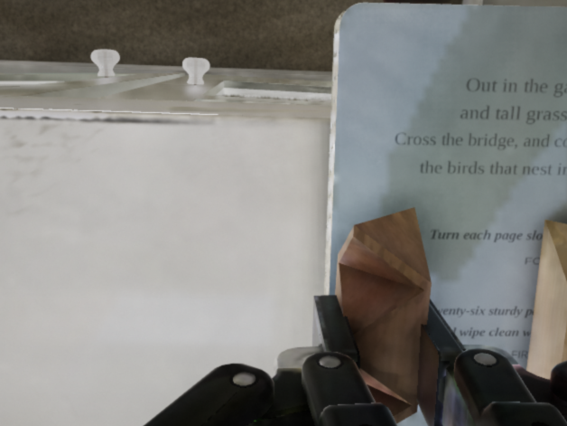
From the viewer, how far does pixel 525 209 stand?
0.603ft

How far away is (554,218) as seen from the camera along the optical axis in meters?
0.185

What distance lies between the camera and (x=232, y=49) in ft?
4.009

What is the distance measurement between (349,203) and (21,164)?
0.348ft

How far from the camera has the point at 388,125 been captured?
17.6 cm

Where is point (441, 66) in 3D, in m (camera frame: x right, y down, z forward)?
(0.046, -0.042, 0.172)

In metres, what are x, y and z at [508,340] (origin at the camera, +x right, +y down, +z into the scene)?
(0.074, 0.042, 0.195)

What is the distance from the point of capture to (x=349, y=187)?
0.180 m

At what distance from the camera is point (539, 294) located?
0.188 meters

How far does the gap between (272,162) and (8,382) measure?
0.402 ft

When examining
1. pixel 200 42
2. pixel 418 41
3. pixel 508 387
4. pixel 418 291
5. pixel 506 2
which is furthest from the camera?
pixel 200 42

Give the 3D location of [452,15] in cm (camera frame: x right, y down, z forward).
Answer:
(4.8, -5.6, 16.9)

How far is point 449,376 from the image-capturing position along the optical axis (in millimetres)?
133

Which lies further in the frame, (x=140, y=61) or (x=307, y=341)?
(x=140, y=61)

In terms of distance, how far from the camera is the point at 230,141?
191 mm

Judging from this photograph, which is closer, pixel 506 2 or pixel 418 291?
pixel 418 291

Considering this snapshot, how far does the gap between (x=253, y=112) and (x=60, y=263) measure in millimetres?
83

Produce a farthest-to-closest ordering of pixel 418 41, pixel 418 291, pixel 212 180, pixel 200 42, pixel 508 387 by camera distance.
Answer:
pixel 200 42 → pixel 212 180 → pixel 418 41 → pixel 418 291 → pixel 508 387

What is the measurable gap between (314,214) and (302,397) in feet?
0.279

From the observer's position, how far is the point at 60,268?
0.200m

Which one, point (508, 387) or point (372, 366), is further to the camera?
point (372, 366)

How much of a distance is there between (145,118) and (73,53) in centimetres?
113.4
